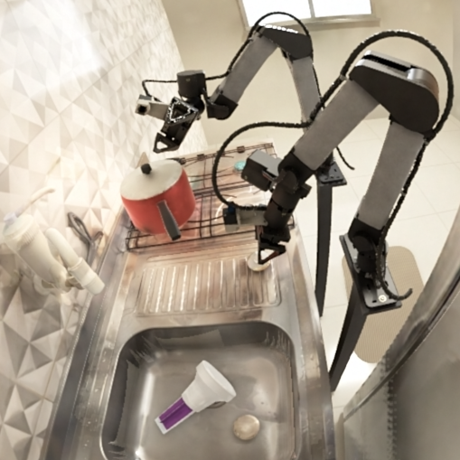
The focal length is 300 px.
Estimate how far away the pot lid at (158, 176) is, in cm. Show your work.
Real size ≈ 18.3 cm
Edges: (119, 189), (181, 169)
Apparent size = √((181 − 119)² + (189 − 169)²) = 65 px
Depth = focal length × real size ÷ apparent size = 300 × 18.3 ÷ 65 = 84.5 cm
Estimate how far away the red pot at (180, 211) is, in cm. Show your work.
Real size ≈ 18.7 cm
Edges: (133, 223), (195, 197)
Apparent size = √((195 − 133)² + (223 − 197)²) = 67 px
Depth = focal length × real size ÷ apparent size = 300 × 18.7 ÷ 67 = 83.7 cm
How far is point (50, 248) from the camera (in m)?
0.438
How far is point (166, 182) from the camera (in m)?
0.773
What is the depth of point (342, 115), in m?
0.374
